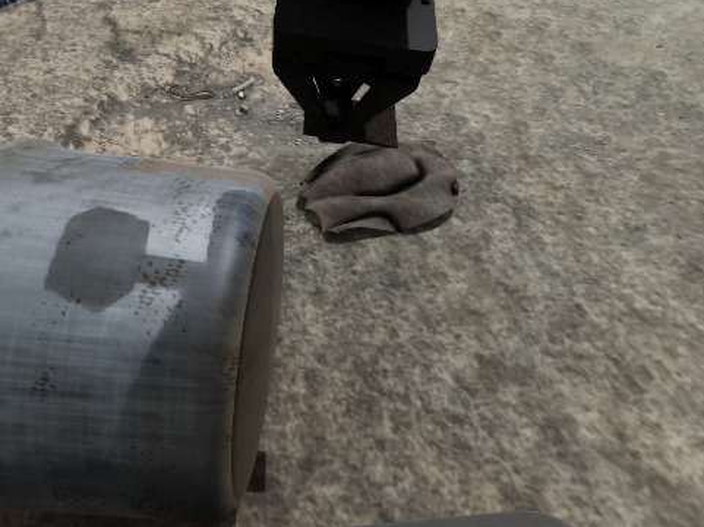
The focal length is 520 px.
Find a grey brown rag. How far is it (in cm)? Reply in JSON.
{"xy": [398, 193], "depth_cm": 62.6}
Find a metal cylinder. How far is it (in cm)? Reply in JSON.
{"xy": [170, 286], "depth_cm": 27.2}
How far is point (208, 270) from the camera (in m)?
0.278
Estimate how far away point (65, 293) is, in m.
0.265
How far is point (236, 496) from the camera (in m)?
0.317
